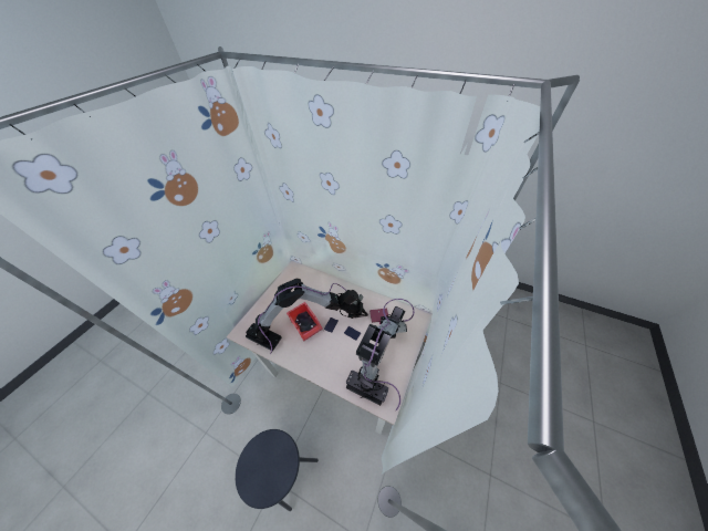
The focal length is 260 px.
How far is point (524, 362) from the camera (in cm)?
204.8
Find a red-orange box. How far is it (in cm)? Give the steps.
Position in the image: (305, 334)
Edges: (295, 306), (313, 335)
Size in pixels = sqrt((313 - 295)^2 + (335 - 306)^2) = 34 px
True size: about 19.4 cm
Distance from the camera = focal length * true size / size in pixels = 260 * 19.4 / 34 = 148.4 cm
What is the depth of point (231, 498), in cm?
157.1
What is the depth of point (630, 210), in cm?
167.2
